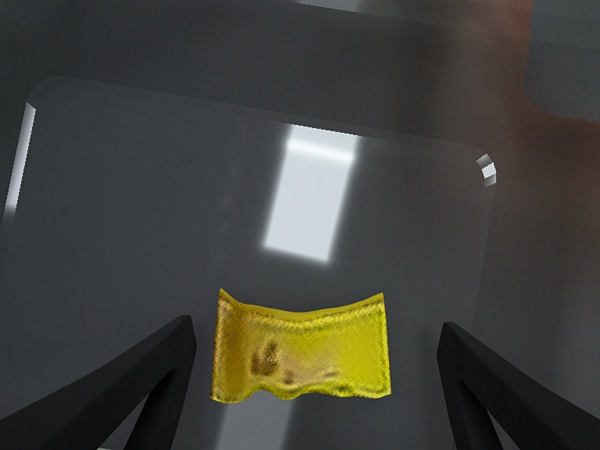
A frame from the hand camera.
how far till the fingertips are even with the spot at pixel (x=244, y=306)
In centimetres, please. Approx. 0.9 centimetres.
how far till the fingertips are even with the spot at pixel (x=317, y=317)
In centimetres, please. Approx. 0.6 centimetres.
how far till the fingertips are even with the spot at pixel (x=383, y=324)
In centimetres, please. Approx. 0.8 centimetres.
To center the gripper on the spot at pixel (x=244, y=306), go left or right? From what I can see, left.
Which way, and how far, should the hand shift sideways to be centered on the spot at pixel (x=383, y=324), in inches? 0.9 inches to the right, approximately.
